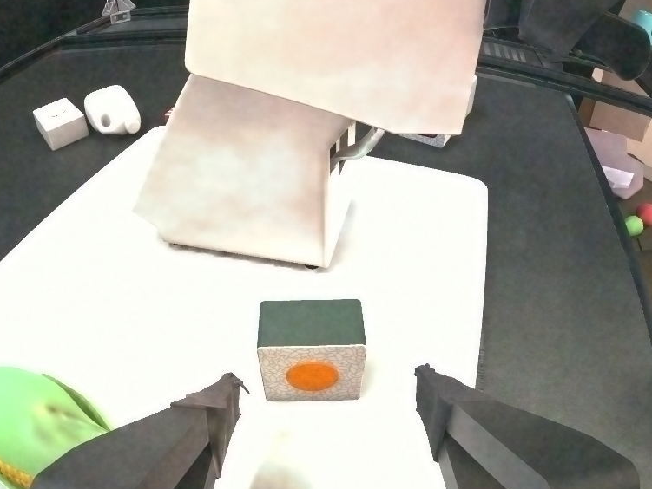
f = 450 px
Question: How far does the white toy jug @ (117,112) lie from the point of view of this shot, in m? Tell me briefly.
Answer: The depth of the white toy jug @ (117,112) is 0.338 m.

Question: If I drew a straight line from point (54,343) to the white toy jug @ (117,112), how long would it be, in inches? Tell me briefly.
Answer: Measured in 3D, the distance from point (54,343) to the white toy jug @ (117,112) is 8.9 in.

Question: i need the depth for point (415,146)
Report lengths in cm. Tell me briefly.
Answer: The depth of point (415,146) is 33.8 cm.

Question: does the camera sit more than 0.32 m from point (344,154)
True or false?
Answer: False.

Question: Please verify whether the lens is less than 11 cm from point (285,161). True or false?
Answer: False.

